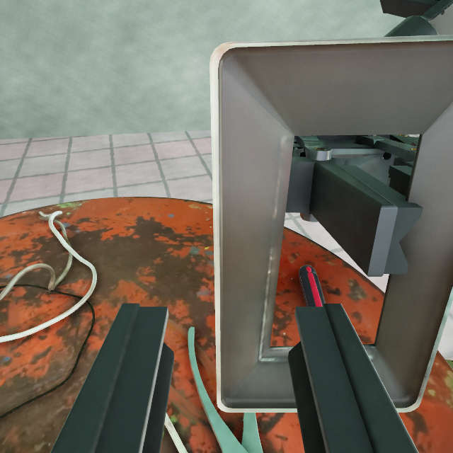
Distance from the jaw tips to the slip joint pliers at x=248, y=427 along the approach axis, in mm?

about 73 mm

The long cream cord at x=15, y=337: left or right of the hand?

left

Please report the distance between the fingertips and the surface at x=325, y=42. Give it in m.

about 0.079 m

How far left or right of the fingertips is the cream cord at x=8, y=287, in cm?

left: 23.3 cm

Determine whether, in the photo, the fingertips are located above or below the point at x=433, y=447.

above

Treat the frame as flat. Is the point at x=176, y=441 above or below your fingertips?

below

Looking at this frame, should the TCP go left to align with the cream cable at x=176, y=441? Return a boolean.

true

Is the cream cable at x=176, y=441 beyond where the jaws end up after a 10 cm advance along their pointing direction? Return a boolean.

false

